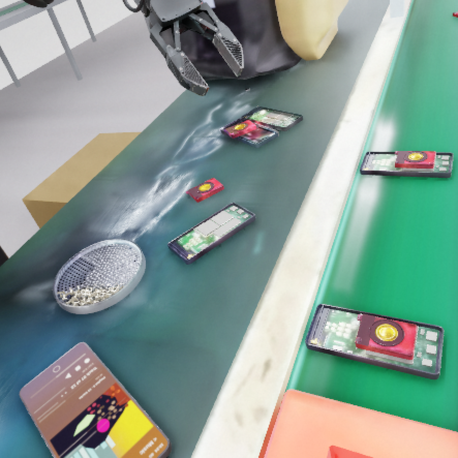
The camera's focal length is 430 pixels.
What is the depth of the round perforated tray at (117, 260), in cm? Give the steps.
Real size ≈ 11.9 cm
Opposite edges: (58, 303), (140, 249)
Size in pixels = √((140 - 58)² + (303 - 249)²) = 98 px
Depth = focal length × real size / size in pixels = 430 × 11.9 / 98 = 52.2 cm
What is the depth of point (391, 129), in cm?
67.7
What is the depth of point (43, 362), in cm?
46.1
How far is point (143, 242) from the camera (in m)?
0.588
